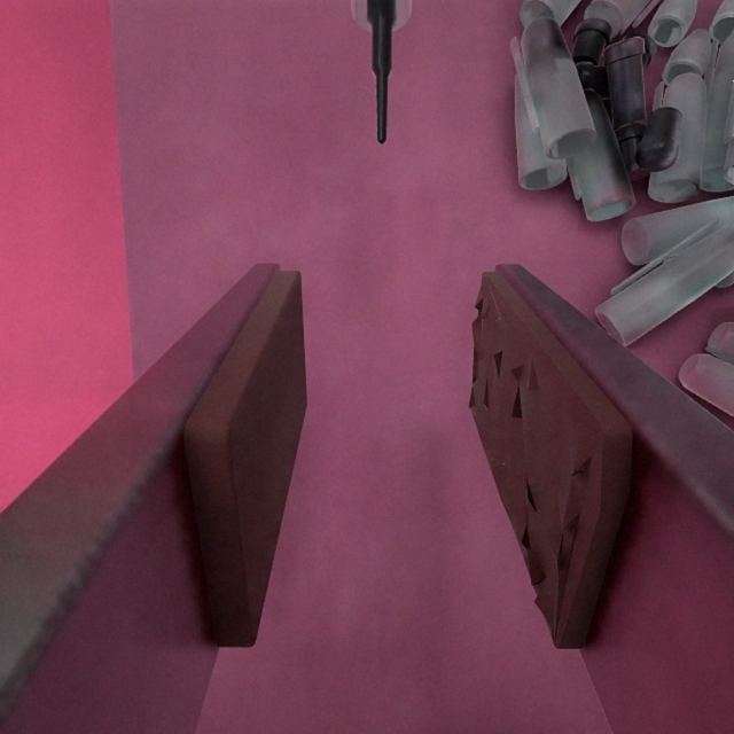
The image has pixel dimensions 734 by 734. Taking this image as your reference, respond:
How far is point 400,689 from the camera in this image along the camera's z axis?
116mm

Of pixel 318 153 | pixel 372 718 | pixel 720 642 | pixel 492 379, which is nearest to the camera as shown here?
pixel 720 642

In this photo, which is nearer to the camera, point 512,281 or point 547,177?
point 512,281

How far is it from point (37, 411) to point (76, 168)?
6.3 cm

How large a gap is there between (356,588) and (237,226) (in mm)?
89

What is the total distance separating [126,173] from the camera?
0.442ft

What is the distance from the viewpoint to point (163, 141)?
136 millimetres

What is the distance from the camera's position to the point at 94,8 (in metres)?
0.146

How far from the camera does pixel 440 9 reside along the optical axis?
14.1 centimetres

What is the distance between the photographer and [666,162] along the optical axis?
12.0 cm

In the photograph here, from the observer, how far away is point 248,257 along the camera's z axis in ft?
0.430

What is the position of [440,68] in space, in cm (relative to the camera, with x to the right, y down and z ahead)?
(1.9, -7.6, 13.9)

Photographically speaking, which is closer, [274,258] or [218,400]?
[218,400]

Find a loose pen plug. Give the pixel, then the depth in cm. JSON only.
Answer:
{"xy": [663, 141], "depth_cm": 11.8}

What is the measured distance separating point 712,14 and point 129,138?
0.153 metres

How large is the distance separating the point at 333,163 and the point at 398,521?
87 mm

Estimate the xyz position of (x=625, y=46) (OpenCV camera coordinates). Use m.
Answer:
(0.057, -0.071, 0.120)

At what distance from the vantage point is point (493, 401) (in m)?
0.066

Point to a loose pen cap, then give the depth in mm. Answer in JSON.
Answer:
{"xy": [552, 91], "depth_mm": 116}
